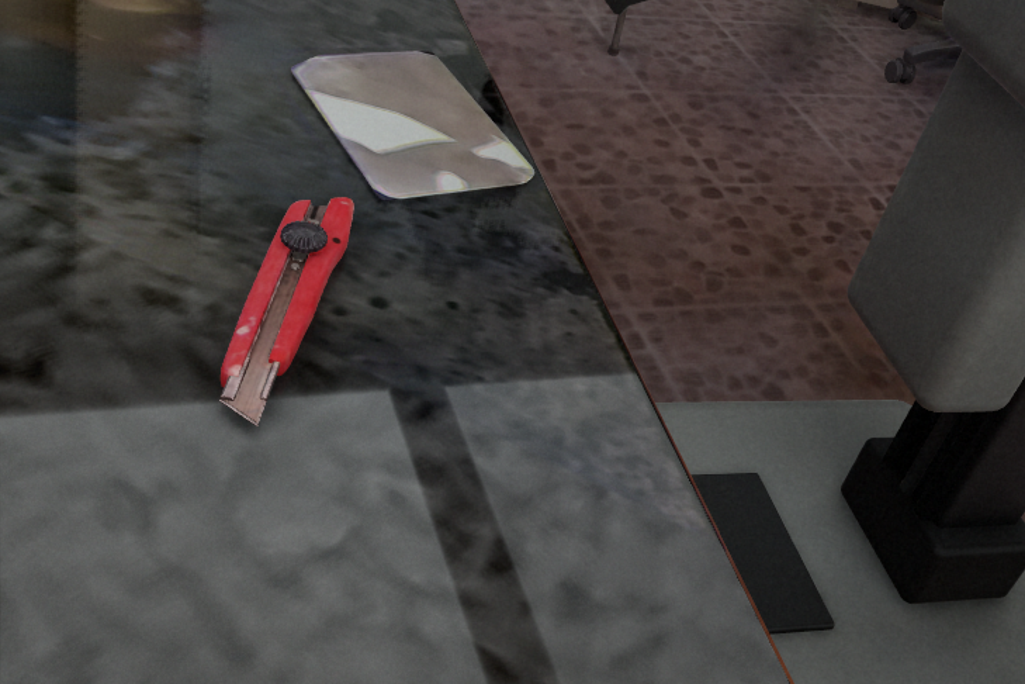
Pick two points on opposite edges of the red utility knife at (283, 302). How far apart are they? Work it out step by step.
Physical size ≈ 3.1 cm
Endpoints: (251, 287), (313, 317)
Size in pixels = √((313 − 251)² + (317 − 287)²) = 69 px
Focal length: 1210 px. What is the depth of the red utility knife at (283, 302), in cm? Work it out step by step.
Depth = focal length × physical size ÷ size in pixels = 1210 × 3.1 ÷ 69 = 54.4 cm
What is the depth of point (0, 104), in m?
0.645
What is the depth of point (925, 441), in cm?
120.6
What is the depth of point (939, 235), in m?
1.015
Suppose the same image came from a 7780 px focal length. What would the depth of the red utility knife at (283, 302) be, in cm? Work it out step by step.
Depth = focal length × physical size ÷ size in pixels = 7780 × 3.1 ÷ 69 = 349.5 cm
